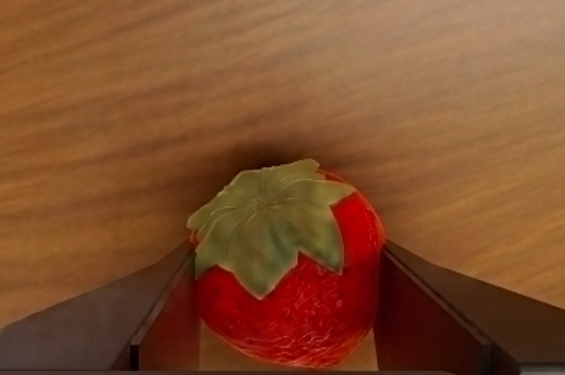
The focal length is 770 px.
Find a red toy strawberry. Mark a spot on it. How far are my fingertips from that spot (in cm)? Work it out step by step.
Where the fingertips would meet: at (290, 264), depth ≈ 16.3 cm
Red toy strawberry: at (291, 245), depth ≈ 13.8 cm
Forward = object depth - fingertip depth = 13.8 - 16.3 = -2.5 cm
Right of the fingertips ≈ -0.1 cm
Down from the fingertips ≈ -0.8 cm
Distance = √(forward² + right² + down²) = √((-2.5)² + (-0.1)² + (-0.8)²) = 2.6 cm
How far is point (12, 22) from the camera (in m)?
0.16
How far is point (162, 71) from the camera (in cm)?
16.6
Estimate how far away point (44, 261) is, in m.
0.18
